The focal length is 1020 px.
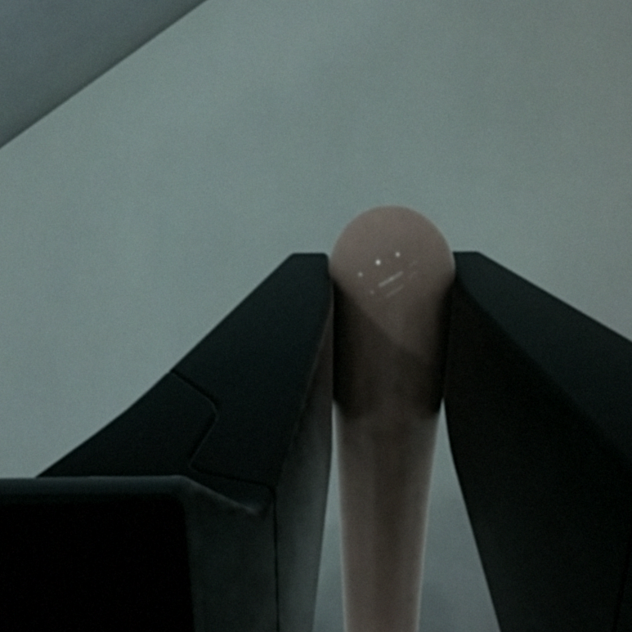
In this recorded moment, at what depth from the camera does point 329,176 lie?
333mm

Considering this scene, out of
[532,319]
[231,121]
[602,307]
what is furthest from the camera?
[231,121]

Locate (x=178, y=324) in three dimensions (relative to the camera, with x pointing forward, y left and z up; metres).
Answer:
(0.359, 0.049, -0.003)

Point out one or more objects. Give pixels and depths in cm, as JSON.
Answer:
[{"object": "spoon", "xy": [401, 387], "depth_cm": 10.0}]

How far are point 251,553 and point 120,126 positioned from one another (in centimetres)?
37.0

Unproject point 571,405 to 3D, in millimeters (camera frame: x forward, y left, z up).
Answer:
(71, -17, -6)

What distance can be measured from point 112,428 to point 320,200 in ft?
0.89

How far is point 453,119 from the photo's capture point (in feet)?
1.02

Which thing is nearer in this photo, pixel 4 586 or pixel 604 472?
pixel 4 586

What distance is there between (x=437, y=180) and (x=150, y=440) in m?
0.25

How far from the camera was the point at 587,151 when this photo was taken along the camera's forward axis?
28.1 cm

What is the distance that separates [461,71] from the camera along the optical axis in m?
0.31

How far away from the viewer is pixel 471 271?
0.326ft

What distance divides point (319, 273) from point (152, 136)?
12.04 inches

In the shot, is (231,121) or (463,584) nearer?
(463,584)

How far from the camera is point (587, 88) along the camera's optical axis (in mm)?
286

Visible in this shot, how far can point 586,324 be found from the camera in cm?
8.5

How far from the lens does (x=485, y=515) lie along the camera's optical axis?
92mm
